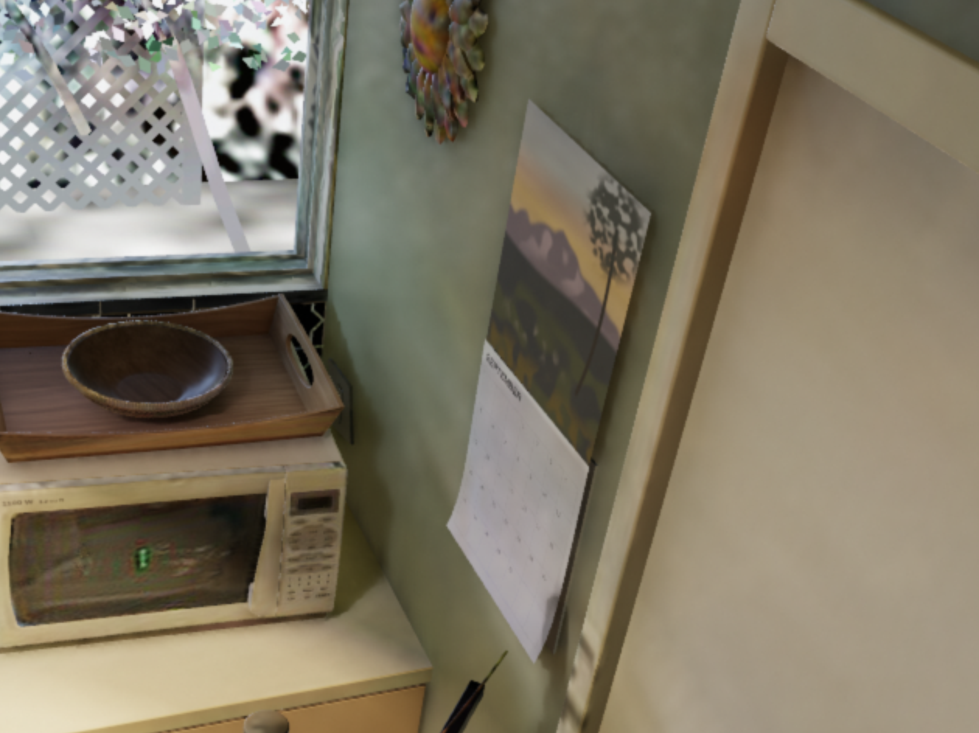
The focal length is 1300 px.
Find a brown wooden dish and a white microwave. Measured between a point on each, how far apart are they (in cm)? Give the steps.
Brown wooden dish: pixel (177, 364), depth: about 203.9 cm
White microwave: pixel (95, 555), depth: about 186.8 cm
Offset across the image: about 31.0 cm
Depth offset = 203.9 - 186.8 = 17.1 cm
Straight-line distance = sqrt(offset across the image^2 + depth offset^2) = sqrt(31.0^2 + 17.1^2) = 35.4 cm
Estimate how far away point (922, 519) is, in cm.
101.9
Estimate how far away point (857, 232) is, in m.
1.04
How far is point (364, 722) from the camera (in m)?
2.09
